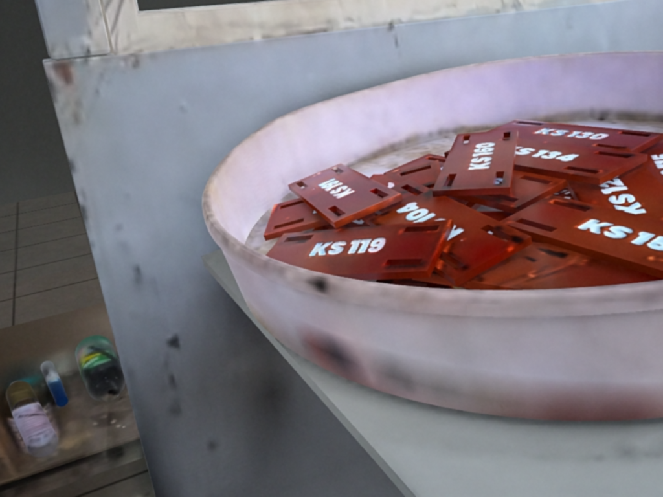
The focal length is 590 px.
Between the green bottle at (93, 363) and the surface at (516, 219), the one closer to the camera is the surface at (516, 219).
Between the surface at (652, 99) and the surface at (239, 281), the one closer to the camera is the surface at (239, 281).
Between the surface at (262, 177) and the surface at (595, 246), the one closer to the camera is the surface at (595, 246).
